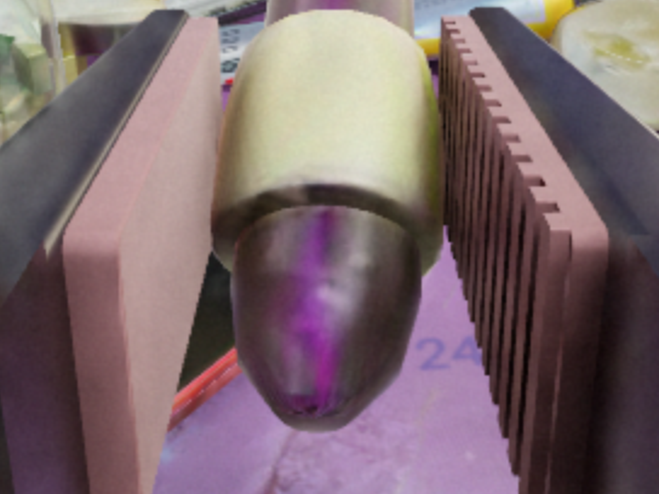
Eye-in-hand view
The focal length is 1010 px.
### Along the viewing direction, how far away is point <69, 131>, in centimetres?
6.7cm

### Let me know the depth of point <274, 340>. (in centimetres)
8.7cm

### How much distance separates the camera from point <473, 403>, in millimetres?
249mm

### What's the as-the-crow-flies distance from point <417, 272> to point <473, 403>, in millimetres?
161mm

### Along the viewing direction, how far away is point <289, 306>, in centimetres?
8.7cm

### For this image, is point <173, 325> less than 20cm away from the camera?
yep

